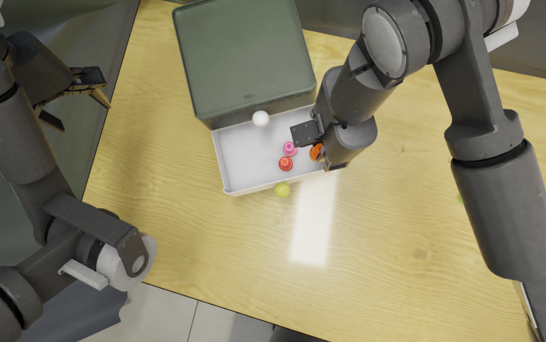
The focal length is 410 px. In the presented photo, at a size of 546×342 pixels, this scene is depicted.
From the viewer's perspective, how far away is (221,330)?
1540 mm

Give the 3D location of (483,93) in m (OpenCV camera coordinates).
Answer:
(0.146, -0.054, 0.285)

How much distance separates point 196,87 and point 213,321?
1.13 meters

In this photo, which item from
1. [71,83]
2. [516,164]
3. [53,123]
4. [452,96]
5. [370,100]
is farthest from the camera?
[53,123]

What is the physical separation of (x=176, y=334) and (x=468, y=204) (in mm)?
1460

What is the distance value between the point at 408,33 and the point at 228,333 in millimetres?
1472

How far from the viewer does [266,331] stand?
1.49 metres

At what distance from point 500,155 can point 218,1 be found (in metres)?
0.53

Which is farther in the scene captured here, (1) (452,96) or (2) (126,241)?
(2) (126,241)

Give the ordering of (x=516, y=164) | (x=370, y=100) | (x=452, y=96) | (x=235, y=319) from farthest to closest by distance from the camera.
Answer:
(x=235, y=319)
(x=370, y=100)
(x=452, y=96)
(x=516, y=164)

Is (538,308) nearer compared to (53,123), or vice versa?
(538,308)

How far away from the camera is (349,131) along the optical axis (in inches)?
16.65

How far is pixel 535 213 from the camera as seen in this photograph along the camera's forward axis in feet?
1.00

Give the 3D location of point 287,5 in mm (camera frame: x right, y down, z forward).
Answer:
(23, -266, 665)

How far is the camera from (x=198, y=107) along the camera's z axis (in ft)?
2.17

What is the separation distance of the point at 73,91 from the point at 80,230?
20.3 cm

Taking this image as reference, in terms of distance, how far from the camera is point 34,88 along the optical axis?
52.5cm

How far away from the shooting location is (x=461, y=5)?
0.26 meters

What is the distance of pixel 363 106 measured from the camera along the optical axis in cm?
35.8

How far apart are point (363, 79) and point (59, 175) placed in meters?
0.40

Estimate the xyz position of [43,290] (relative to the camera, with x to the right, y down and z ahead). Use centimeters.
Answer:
(-26.6, 13.8, 47.8)

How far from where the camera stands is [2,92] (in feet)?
1.32

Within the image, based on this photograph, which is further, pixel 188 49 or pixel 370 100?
pixel 188 49
